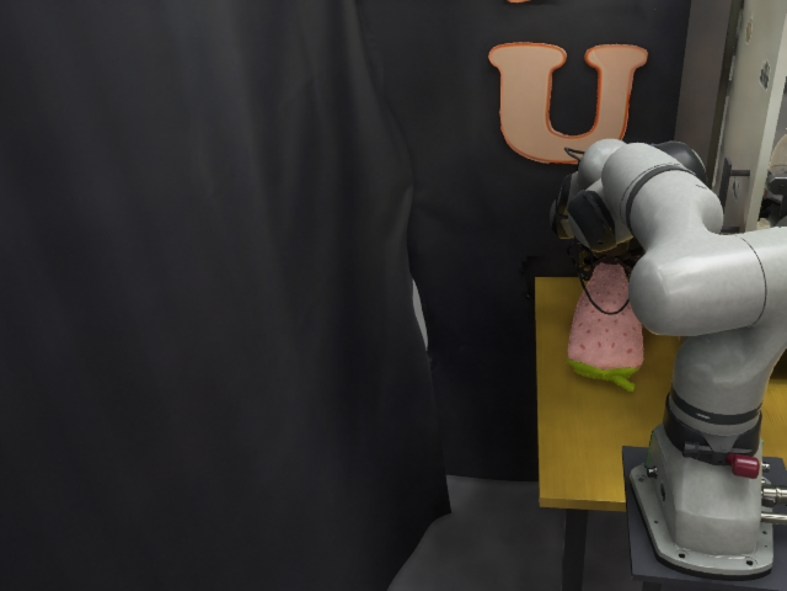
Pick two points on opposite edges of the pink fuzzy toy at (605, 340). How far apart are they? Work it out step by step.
Physical size ≈ 15.5 cm
Edge pixels: (570, 332), (642, 349)
Apparent size = √((642 − 570)² + (349 − 332)²) = 74 px
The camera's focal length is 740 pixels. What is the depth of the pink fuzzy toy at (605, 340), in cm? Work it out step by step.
Depth = focal length × physical size / apparent size = 740 × 15.5 / 74 = 155.0 cm
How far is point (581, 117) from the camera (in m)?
1.714
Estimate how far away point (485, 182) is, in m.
1.880
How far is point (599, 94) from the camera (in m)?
1.661
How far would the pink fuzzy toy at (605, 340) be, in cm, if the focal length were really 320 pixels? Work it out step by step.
Depth = focal length × physical size / apparent size = 320 × 15.5 / 74 = 67.0 cm
